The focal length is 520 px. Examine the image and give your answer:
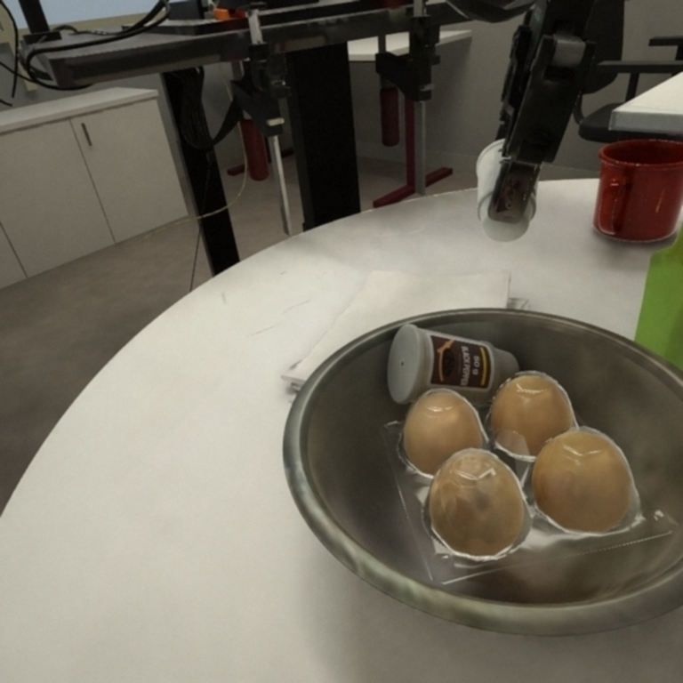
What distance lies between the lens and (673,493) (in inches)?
9.24

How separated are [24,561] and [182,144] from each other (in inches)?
49.83

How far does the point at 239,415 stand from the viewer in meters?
0.379

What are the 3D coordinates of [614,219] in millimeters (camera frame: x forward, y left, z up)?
(535, -279, 125)

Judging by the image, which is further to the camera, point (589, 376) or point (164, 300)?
point (164, 300)

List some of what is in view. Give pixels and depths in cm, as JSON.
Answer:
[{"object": "clamp", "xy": [419, 88], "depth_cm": 64.8}, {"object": "eggs", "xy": [486, 461], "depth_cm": 22.3}, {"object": "red cup", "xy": [642, 175], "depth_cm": 49.8}]

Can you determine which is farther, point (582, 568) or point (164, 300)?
point (164, 300)

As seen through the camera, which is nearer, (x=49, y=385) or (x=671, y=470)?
(x=671, y=470)

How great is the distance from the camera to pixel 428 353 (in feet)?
0.906

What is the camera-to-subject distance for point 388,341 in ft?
1.029

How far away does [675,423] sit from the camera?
247mm

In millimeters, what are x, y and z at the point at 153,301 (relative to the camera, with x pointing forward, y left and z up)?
(2149, 774, 166)

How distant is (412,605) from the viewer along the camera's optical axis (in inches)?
6.92

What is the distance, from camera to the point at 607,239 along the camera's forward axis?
0.551 meters

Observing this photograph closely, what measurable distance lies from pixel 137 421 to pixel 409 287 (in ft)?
0.821

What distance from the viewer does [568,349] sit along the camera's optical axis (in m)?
0.301

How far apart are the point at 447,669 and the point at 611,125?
1.036m

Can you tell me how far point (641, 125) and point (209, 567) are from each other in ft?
3.415
